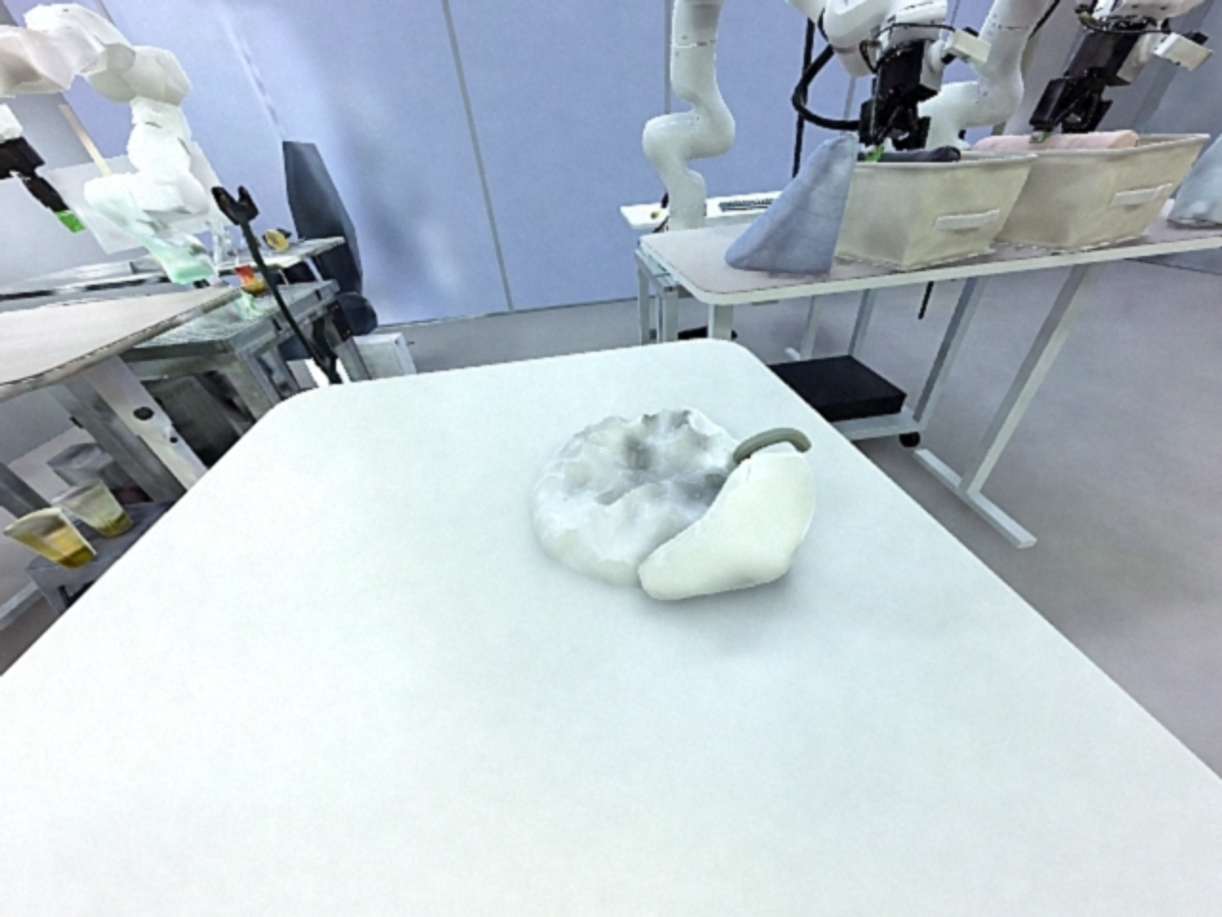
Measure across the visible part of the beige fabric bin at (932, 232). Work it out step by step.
Physical size ≈ 16.6 cm
Opposite edges: (932, 162), (939, 263)
Apparent size = √((939 − 932)² + (263 − 162)²) = 101 px
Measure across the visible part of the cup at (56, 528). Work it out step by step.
Physical size ≈ 11.0 cm
Opposite edges: (42, 555), (64, 514)
Apparent size = √((64 − 42)² + (555 − 514)²) = 47 px
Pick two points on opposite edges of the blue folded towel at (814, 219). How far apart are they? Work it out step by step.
Physical size ≈ 11.8 cm
Opposite edges: (783, 191), (837, 240)
Apparent size = √((837 − 783)² + (240 − 191)²) = 73 px
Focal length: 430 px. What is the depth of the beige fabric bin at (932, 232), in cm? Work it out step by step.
Distance = focal length × physical size / apparent size = 430 × 16.6 / 101 = 70.7 cm
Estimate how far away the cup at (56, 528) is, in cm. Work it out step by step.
Distance = focal length × physical size / apparent size = 430 × 11.0 / 47 = 100.6 cm
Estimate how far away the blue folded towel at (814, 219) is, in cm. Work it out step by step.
Distance = focal length × physical size / apparent size = 430 × 11.8 / 73 = 69.5 cm
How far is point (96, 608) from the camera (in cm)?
28.5
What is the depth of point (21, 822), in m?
0.190
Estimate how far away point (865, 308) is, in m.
1.876
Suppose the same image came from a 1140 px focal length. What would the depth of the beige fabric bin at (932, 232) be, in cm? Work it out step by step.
Distance = focal length × physical size / apparent size = 1140 × 16.6 / 101 = 187.4 cm
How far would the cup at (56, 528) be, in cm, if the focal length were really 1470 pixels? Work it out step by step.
Distance = focal length × physical size / apparent size = 1470 × 11.0 / 47 = 344.0 cm
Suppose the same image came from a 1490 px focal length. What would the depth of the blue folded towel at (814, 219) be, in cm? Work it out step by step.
Distance = focal length × physical size / apparent size = 1490 × 11.8 / 73 = 240.8 cm
